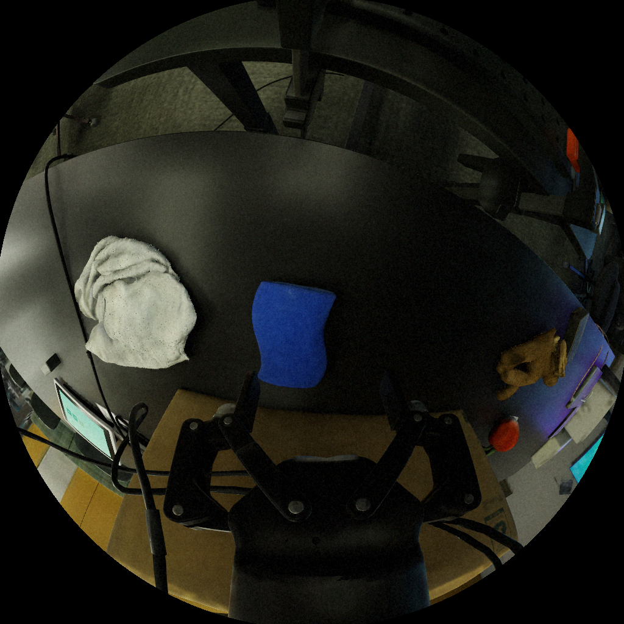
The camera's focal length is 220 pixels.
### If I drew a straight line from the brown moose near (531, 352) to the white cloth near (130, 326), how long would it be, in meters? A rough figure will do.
Roughly 0.51 meters.

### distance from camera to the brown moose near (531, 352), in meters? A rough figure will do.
0.20 meters from the camera.

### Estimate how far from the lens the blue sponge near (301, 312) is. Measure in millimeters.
Its depth is about 183 millimeters.

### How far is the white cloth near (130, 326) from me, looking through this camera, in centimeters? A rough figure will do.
That's 17 centimeters.

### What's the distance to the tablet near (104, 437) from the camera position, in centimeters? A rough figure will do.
It's about 34 centimeters away.

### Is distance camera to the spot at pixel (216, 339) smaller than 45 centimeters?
yes

